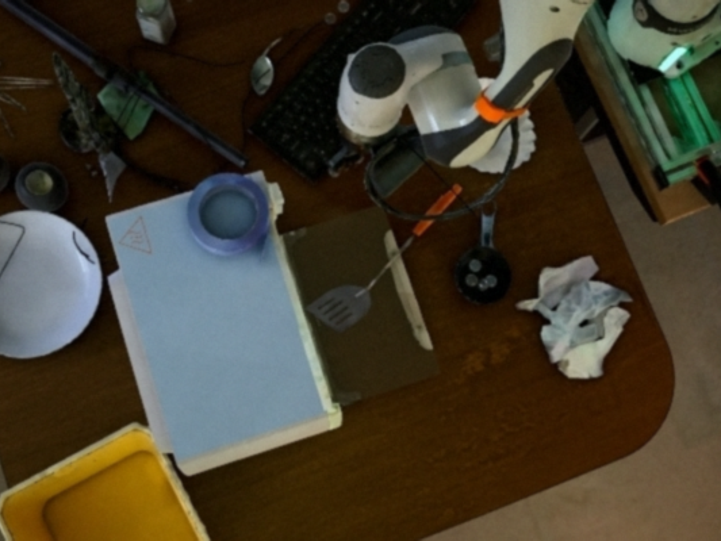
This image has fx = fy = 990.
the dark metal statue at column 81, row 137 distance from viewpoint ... 1.52 m
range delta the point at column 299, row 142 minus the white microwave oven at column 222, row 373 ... 0.26 m
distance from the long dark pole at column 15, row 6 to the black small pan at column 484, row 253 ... 0.83 m
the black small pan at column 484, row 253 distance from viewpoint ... 1.53 m
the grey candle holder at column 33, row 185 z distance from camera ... 1.47 m
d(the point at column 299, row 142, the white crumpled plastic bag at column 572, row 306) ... 0.49 m
